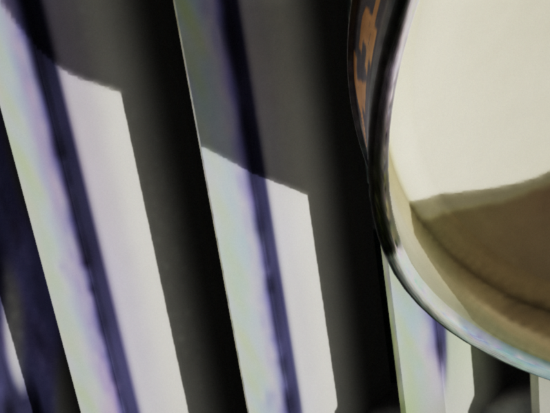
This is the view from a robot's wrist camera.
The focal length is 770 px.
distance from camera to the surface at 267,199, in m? Roughly 0.190 m from the viewpoint.
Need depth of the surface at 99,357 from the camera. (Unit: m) 0.195 m or so.
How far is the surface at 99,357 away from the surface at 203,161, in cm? That's roughly 5.7 cm.
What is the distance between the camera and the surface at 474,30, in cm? About 16.3 cm.
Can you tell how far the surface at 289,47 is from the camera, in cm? I'd estimate 19.1 cm.
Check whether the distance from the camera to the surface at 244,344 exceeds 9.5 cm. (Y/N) Y
